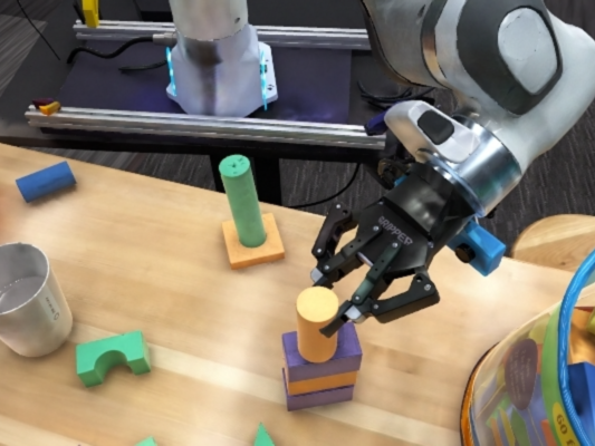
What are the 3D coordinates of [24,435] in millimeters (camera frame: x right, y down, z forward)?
(-304, 237, 645)

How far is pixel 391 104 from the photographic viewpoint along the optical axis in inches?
38.94

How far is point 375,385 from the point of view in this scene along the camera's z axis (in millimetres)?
672

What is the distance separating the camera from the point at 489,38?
44.1 cm

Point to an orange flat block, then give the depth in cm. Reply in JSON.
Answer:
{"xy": [234, 246], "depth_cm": 78.5}

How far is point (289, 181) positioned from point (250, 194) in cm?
154.5

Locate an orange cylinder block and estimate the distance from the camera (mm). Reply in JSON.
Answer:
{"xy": [313, 345], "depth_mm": 531}

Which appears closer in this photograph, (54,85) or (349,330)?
(349,330)

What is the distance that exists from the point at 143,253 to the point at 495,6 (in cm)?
55.7

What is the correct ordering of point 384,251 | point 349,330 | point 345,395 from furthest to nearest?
1. point 345,395
2. point 349,330
3. point 384,251

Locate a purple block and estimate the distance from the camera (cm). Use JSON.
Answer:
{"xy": [295, 404], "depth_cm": 64.1}

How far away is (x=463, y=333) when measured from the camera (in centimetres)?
71.2

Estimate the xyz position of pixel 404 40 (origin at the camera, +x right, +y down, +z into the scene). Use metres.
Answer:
(0.097, -0.165, 0.518)

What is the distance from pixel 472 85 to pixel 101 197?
1.971 ft

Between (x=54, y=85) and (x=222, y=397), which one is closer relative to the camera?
(x=222, y=397)

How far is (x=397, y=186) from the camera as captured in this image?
1.701 feet

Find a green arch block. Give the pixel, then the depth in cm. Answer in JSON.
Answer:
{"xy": [98, 358], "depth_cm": 66.4}

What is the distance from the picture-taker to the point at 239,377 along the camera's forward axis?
2.239 feet

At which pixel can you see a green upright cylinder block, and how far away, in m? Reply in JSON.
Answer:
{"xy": [233, 177], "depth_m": 0.684}

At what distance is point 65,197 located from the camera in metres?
0.874

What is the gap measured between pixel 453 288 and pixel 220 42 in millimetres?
476

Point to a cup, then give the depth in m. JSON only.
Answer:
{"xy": [22, 275], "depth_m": 0.708}

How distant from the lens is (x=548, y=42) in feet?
1.496
